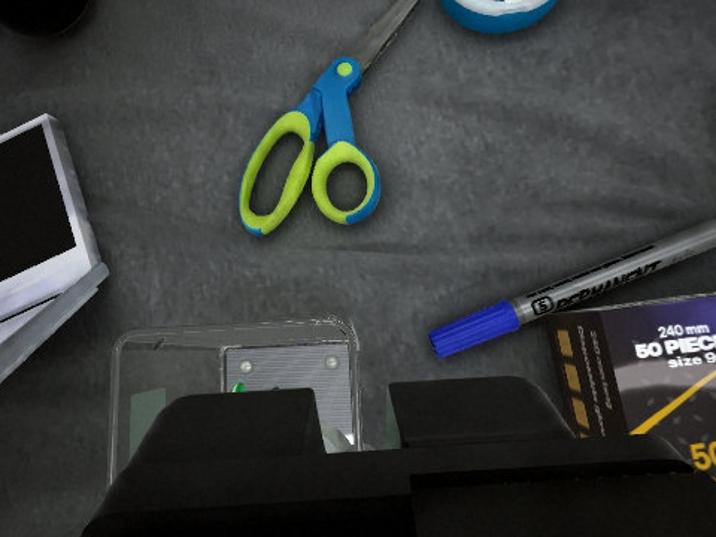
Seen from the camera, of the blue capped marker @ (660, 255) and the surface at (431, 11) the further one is the surface at (431, 11).
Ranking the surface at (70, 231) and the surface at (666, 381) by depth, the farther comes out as the surface at (70, 231).
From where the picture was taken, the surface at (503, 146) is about 9.0 in away.
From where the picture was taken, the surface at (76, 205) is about 9.8 in away.
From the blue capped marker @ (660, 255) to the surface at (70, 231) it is 13.4 in.
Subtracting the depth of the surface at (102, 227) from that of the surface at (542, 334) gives -1.6 in.
